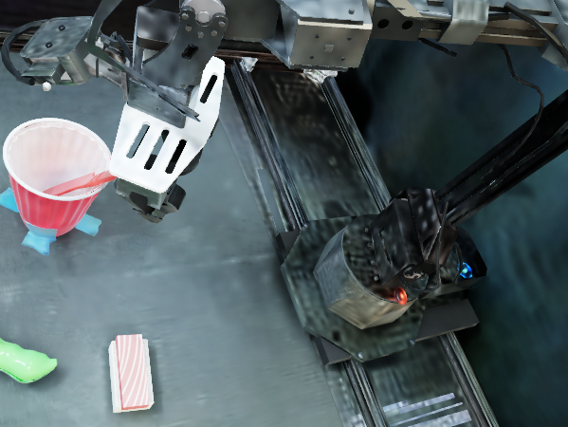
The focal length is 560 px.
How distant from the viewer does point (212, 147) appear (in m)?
0.817

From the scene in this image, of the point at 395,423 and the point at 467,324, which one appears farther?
the point at 467,324

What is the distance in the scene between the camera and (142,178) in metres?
0.408

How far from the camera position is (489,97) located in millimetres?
744

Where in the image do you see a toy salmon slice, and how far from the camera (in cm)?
(137, 388), 55.2 cm

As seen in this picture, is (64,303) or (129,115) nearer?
(129,115)

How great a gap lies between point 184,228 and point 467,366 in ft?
1.428

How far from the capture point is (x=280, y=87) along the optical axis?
0.953 m

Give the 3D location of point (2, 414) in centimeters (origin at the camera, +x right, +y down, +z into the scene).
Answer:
(-26.8, 19.1, 52.2)

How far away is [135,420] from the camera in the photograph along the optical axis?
0.565 m

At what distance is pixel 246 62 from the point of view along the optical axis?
3.014 feet

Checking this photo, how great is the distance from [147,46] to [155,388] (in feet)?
1.215

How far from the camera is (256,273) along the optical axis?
2.381 feet

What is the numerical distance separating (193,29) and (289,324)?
0.438m

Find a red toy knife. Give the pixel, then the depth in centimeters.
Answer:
(82, 183), 58.9 centimeters

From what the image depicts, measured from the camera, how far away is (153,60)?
0.367 meters

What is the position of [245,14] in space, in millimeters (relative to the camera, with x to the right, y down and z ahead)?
(-23, -120, 352)

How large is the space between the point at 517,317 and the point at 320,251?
295 millimetres

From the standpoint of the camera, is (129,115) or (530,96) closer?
(129,115)
